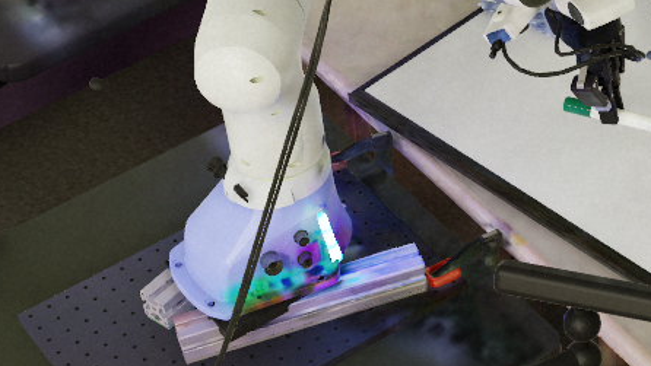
[INFO] estimated depth of point [280, 117]: 7.2 feet
[INFO] point [159, 143] camera distance: 12.5 feet
[INFO] range point [371, 305] to point [318, 223]: 0.4 feet
[INFO] depth reading for point [371, 305]: 7.8 feet
[INFO] point [159, 143]–point [457, 318] distance: 5.0 feet
[INFO] camera-to-point [318, 223] distance: 7.6 feet
[INFO] distance camera to point [513, 12]: 7.6 feet
